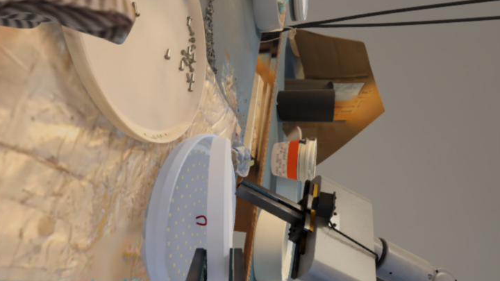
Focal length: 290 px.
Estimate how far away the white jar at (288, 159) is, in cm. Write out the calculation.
Real size ≈ 9.9 cm
Edges: (287, 178), (290, 140)
Size in the image = √((290 − 287)² + (178 − 140)²) = 38 px
Distance from the camera = focal length × real size ÷ size in the image = 290 × 9.9 ÷ 38 = 75.6 cm
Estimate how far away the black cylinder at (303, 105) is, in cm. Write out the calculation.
Real size ≈ 15.0 cm
Edges: (276, 105), (334, 105)
Size in the image = 334 − 276 = 58 px
Distance from the camera = focal length × real size ÷ size in the image = 290 × 15.0 ÷ 58 = 75.0 cm
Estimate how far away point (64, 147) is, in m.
0.17
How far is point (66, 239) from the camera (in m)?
0.17
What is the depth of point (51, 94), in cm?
16.0
